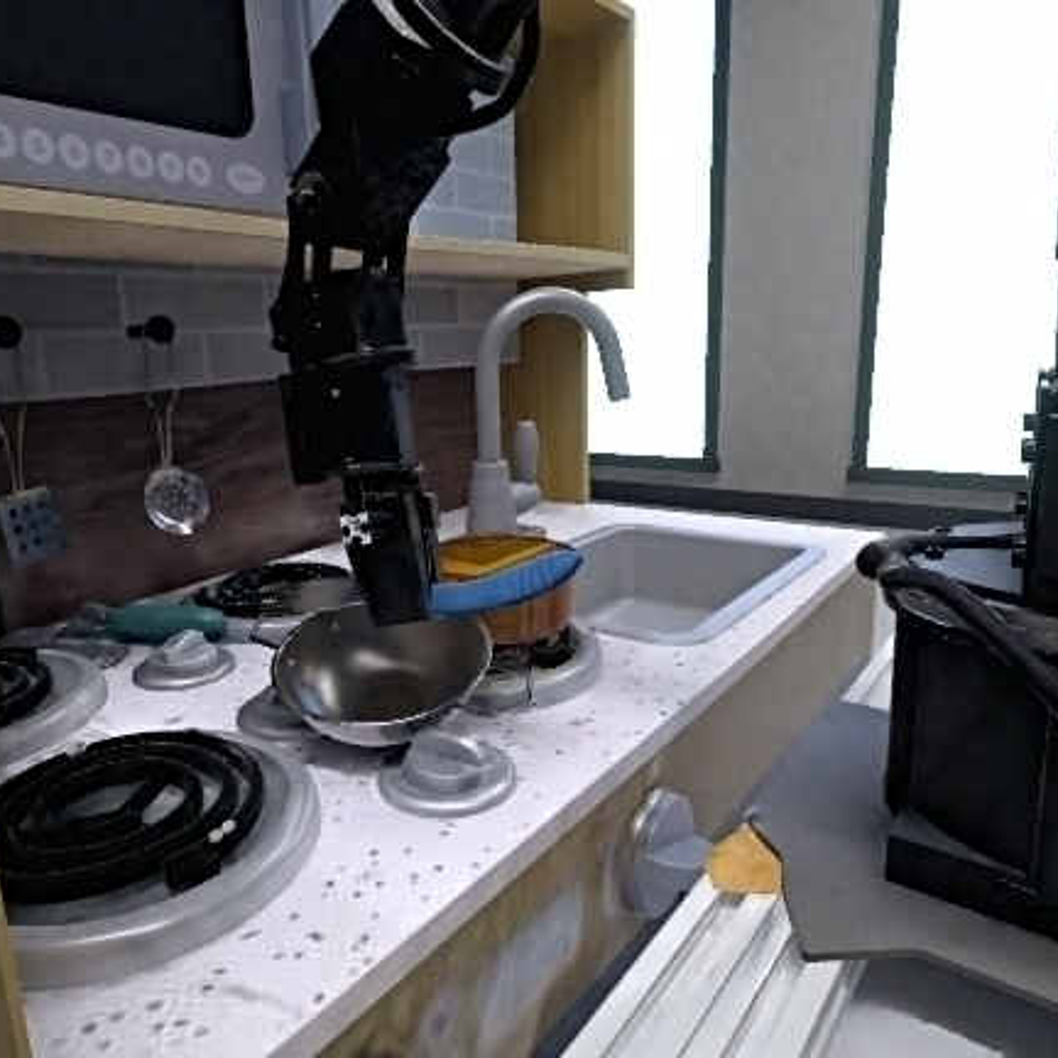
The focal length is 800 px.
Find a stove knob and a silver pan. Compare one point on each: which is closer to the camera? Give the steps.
Stove knob: at (473, 760), depth ≈ 30.4 cm
Silver pan: at (361, 669), depth ≈ 38.7 cm
Depths: 30.4 < 38.7
Closer to the camera: stove knob
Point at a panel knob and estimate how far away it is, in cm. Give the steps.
Position in the image: (664, 841)
Edges: (641, 913), (692, 811)
Size in the image = √((692 - 641)² + (913 - 811)²) = 114 px
Real size ≈ 5.5 cm
Depth = focal length × real size / size in the image = 800 × 5.5 / 114 = 38.6 cm
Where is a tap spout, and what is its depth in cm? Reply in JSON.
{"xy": [520, 304], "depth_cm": 62.3}
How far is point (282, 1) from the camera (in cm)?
43.5
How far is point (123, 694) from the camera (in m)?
0.415
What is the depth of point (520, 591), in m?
0.310
